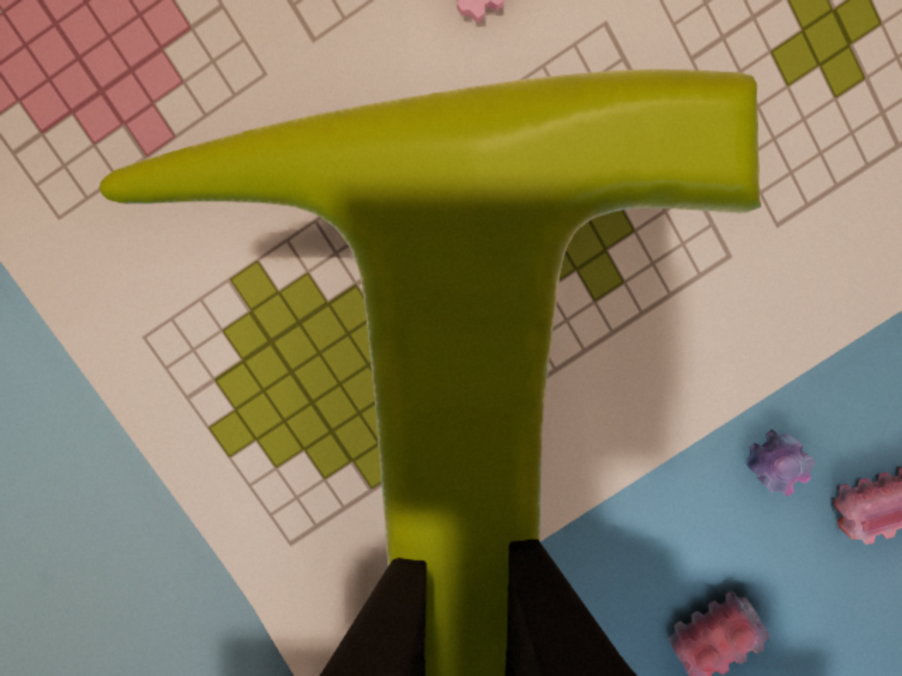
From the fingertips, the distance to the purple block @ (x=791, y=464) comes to 77 mm.
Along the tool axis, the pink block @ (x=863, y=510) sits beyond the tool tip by 49 mm.
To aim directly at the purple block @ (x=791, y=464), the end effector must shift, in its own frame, down.
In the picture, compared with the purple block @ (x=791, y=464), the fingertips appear lower.
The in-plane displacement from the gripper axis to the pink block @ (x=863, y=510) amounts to 71 mm right and 29 mm down.
